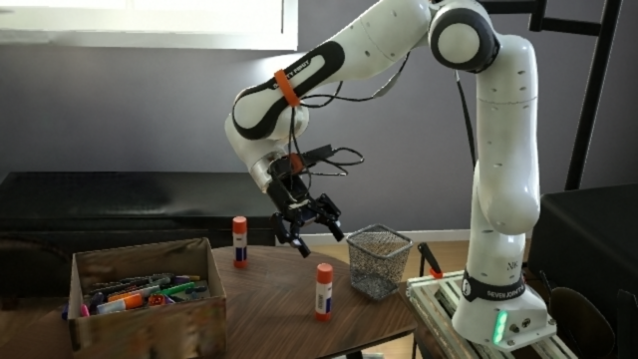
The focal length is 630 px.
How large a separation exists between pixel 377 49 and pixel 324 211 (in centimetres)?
34.8

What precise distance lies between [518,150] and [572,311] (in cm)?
49.2

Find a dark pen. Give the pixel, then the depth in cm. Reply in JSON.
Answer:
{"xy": [119, 288], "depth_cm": 111.5}

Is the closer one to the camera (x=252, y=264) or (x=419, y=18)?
(x=419, y=18)

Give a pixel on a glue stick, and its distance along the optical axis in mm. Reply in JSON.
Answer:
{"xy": [242, 244], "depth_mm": 1250}

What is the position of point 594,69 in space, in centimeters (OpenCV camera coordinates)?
(68.0, -27.2, 155.7)

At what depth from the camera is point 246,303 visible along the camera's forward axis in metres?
1.163

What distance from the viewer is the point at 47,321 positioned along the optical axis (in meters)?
1.093

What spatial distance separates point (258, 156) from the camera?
4.212 ft

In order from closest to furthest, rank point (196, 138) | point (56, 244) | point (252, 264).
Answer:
point (252, 264)
point (56, 244)
point (196, 138)

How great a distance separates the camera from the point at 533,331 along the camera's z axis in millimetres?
1360

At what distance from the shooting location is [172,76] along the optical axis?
117.33 inches

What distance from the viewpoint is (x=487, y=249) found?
49.80 inches

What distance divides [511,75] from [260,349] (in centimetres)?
64.0

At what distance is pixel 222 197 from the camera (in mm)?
2900

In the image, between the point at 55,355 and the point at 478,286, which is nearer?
the point at 55,355

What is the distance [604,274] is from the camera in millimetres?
1402

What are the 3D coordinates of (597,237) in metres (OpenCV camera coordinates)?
(0.630, 0.132, 1.428)

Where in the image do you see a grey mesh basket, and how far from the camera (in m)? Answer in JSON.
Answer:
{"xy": [374, 287], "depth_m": 1.165}

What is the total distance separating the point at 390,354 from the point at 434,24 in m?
1.844
